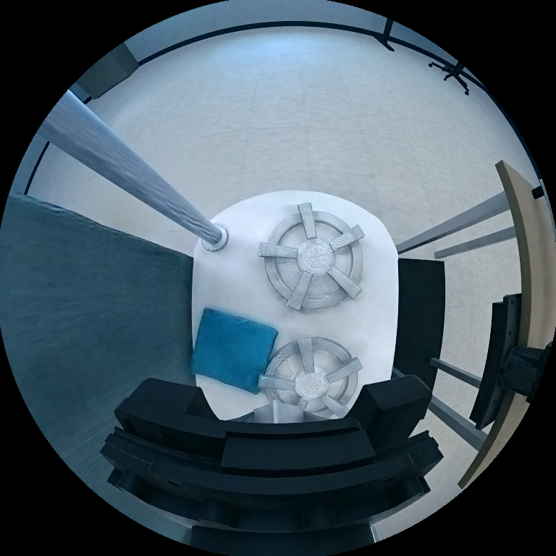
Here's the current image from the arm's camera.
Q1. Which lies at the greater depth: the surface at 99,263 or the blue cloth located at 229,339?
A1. blue cloth located at 229,339

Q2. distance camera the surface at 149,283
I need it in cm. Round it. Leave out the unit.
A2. 17

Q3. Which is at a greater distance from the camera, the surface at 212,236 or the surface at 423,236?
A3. surface at 423,236

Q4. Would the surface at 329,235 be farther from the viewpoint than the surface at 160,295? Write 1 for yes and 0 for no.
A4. 1

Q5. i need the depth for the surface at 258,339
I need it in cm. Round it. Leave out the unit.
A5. 24

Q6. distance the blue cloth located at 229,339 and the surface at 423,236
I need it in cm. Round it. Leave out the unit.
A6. 60

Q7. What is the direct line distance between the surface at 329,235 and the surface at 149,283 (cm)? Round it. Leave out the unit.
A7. 22

